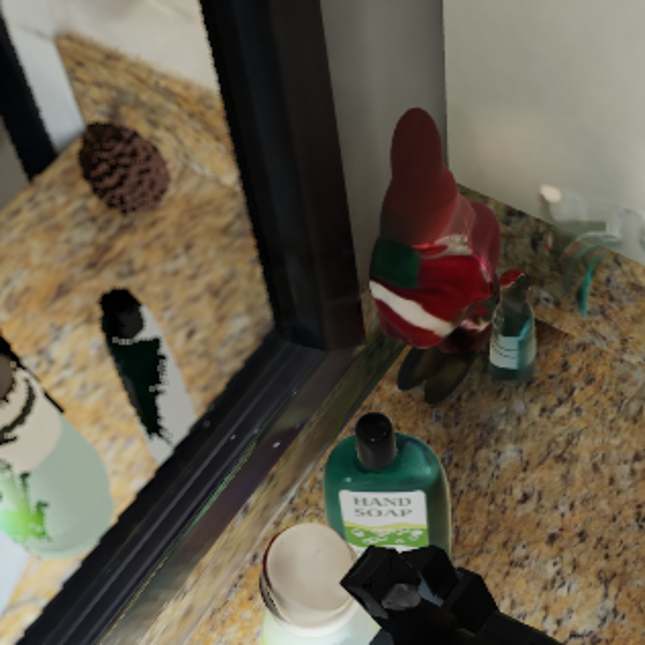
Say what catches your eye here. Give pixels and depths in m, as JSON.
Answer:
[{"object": "small bottle", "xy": [507, 319], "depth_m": 0.918}]

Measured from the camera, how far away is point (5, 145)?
0.541m

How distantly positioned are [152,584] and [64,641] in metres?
0.059

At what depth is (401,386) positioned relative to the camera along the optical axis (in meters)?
0.976

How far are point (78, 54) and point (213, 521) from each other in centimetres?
34.1

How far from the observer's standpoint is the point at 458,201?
818 millimetres

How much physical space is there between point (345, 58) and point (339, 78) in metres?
0.013

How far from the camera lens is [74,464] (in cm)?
68.3

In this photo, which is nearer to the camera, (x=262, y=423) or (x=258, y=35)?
(x=258, y=35)

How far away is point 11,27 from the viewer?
516mm

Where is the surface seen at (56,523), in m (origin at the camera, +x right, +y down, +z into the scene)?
(-0.135, 0.103, 0.692)

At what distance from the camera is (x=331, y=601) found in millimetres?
675

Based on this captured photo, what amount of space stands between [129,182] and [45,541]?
19.8 cm

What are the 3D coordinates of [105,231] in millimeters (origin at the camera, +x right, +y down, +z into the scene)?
(-100, -43, 622)

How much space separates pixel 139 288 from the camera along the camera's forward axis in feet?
2.188

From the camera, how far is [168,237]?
670 millimetres
